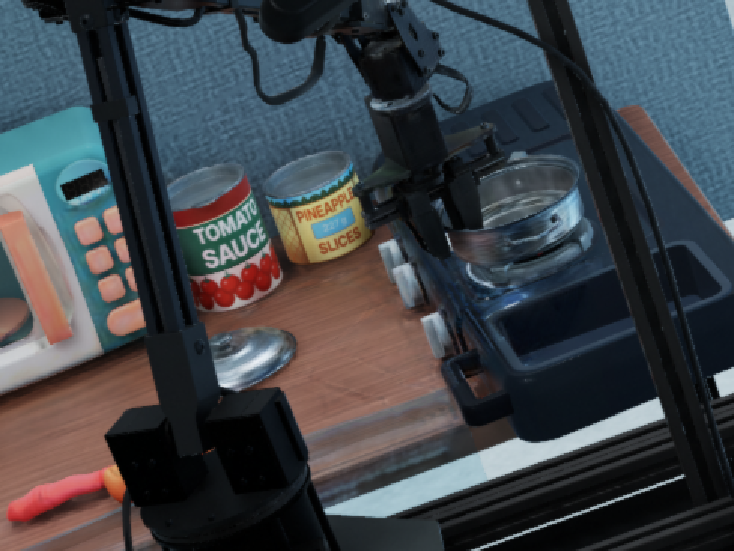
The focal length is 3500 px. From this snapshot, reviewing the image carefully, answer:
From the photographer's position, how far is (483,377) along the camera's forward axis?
2.19 meters

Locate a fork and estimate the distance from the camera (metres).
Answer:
(59, 494), 2.237 metres

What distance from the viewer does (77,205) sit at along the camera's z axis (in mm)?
2392

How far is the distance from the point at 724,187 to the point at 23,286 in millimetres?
539

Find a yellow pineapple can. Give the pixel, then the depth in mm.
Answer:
[322, 208], 2452 mm

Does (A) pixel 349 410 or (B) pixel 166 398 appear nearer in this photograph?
(B) pixel 166 398

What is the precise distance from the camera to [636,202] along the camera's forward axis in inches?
89.71

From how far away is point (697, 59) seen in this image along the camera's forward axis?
2.56 meters

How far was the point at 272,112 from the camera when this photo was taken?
252.1cm

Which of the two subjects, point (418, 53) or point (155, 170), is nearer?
point (155, 170)

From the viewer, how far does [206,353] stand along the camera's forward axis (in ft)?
6.39

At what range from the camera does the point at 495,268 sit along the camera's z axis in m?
2.23

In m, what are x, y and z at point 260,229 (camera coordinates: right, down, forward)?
(-0.074, -0.032, 2.447)

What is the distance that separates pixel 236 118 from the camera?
251.8 cm

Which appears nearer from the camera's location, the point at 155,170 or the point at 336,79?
the point at 155,170

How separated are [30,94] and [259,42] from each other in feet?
0.55

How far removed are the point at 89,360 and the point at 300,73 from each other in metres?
0.26

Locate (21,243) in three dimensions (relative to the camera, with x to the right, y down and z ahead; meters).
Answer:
(-0.234, -0.022, 2.380)

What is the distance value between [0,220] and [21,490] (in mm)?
200
